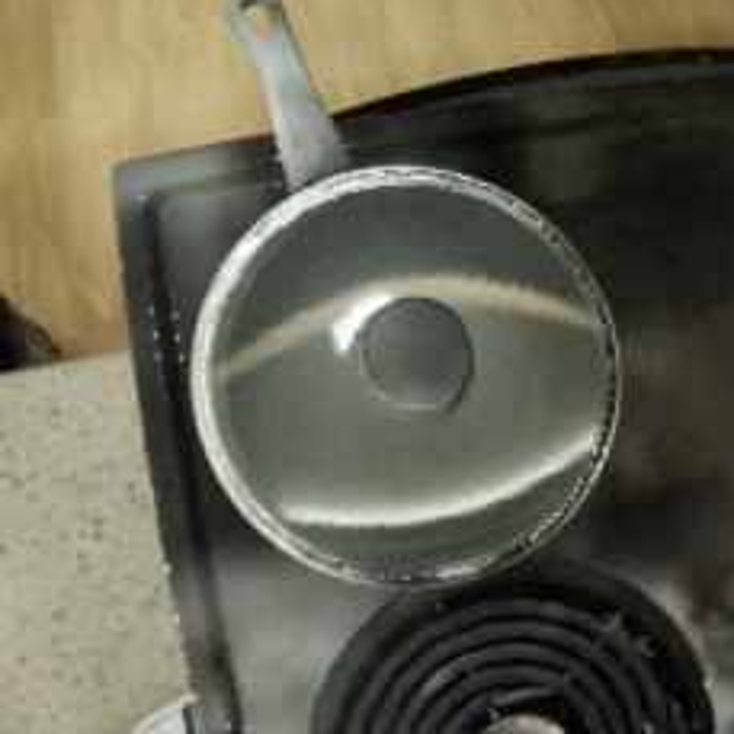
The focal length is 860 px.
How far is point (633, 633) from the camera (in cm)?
45.6
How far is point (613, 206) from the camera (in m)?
0.508
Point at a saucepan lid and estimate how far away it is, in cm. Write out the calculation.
Location: (363, 415)
Endpoints: (256, 228), (554, 525)
Span in the image = √((554 − 256)² + (525 − 228)²) = 421 px
True span ≈ 18.8 cm
Depth = focal length × true span / span in the image = 860 × 18.8 / 421 = 38.4 cm
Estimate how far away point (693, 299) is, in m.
0.496
